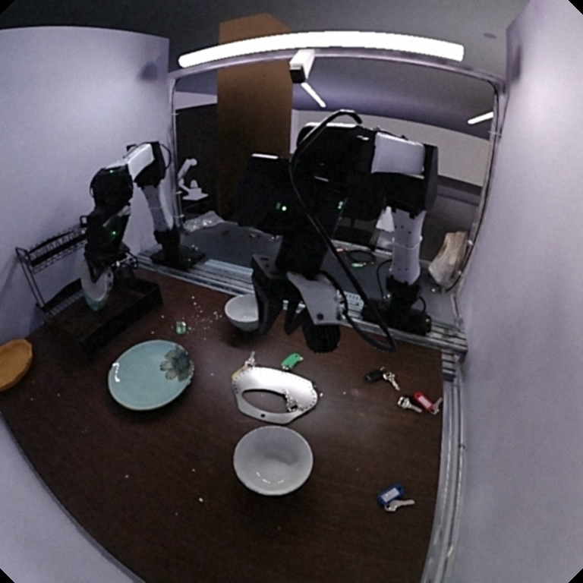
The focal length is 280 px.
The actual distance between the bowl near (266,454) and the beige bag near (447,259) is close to 83.2 centimeters.
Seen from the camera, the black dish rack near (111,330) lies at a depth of 57.1 centimeters.
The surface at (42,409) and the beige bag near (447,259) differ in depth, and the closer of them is the surface at (42,409).
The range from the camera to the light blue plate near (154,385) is 50.5 centimeters.
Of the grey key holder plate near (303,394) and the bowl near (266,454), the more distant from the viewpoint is the grey key holder plate.
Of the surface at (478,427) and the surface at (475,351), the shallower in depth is the surface at (478,427).
